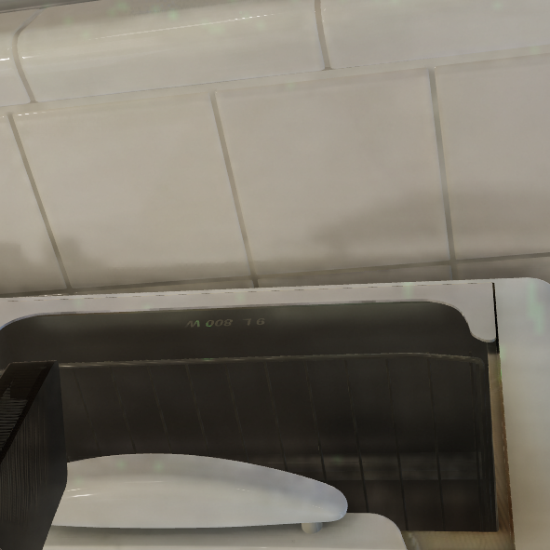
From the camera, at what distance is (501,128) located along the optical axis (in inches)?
19.47

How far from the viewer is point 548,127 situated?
1.610 ft

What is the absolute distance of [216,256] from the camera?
56.1 cm

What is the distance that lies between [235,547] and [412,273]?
0.694 ft

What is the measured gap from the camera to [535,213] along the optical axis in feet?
1.700

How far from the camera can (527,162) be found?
0.503 metres

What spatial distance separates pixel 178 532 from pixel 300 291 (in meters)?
0.165

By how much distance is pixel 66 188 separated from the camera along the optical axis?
55.0cm

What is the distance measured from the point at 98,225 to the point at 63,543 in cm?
20.6

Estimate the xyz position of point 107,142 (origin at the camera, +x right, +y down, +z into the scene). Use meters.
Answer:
(-0.089, -0.070, 0.530)

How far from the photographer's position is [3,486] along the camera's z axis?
0.125m

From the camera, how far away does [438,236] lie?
0.534 m

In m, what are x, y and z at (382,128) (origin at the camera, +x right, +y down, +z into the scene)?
(0.054, -0.074, 0.504)

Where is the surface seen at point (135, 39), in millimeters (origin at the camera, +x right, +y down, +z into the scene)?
(-69, -117, 493)

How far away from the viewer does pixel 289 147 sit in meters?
0.517

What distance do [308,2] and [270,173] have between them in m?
0.095

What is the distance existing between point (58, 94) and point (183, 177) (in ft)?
0.257
